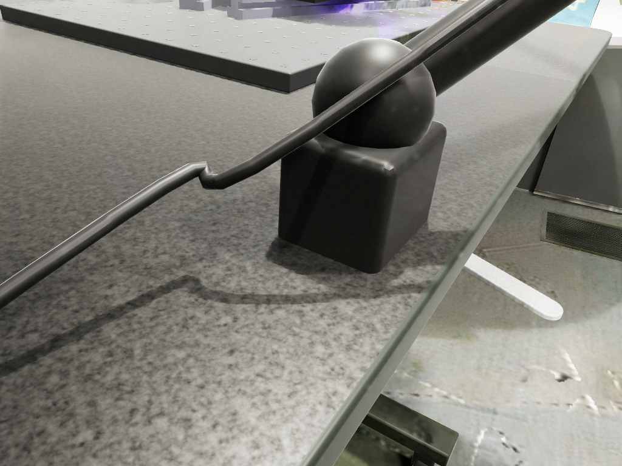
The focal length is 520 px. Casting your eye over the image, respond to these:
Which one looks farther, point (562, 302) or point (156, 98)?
point (562, 302)

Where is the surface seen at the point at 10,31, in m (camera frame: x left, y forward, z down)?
(0.243, 0.418, -0.163)

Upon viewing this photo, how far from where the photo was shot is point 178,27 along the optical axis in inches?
16.35

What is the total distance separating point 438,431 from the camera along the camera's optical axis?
0.93 meters

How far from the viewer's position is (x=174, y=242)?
0.572ft

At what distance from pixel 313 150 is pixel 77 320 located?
0.270 ft

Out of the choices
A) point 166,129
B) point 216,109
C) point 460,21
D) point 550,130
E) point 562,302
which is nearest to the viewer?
point 460,21

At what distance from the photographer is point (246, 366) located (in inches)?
5.08

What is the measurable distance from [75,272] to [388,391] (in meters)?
1.07

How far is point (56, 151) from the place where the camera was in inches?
9.03

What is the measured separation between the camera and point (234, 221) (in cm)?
18.8

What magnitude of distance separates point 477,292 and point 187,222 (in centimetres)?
139.5

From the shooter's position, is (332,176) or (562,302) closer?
(332,176)

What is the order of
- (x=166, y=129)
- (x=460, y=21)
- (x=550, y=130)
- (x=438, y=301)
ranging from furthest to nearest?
(x=550, y=130), (x=166, y=129), (x=438, y=301), (x=460, y=21)

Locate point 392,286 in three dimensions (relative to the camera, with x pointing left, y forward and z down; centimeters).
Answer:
(-2.5, 16.2, 1.7)

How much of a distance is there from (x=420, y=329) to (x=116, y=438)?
95mm

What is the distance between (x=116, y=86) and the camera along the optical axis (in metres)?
0.32

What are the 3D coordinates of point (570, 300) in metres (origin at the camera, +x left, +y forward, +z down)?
(-0.738, 1.469, 0.191)

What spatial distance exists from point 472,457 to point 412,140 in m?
1.02

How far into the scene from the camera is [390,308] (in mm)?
152

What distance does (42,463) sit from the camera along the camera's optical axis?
0.10m

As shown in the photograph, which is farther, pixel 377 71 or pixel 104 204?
pixel 104 204

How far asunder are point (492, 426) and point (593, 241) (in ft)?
3.14
